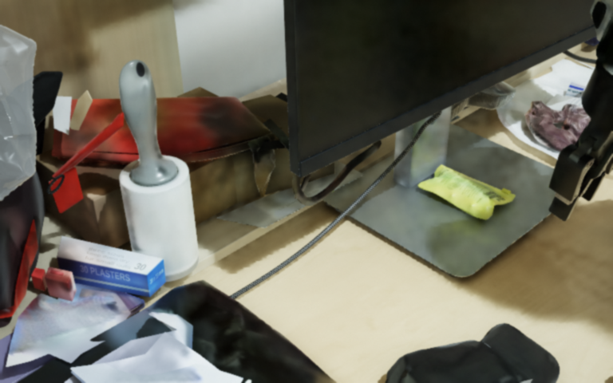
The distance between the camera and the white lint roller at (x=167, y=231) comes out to seven hundred eighty-six millimetres.
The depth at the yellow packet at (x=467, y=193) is nine hundred twenty-five millimetres.
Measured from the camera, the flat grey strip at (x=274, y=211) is nine hundred eighteen millimetres away.
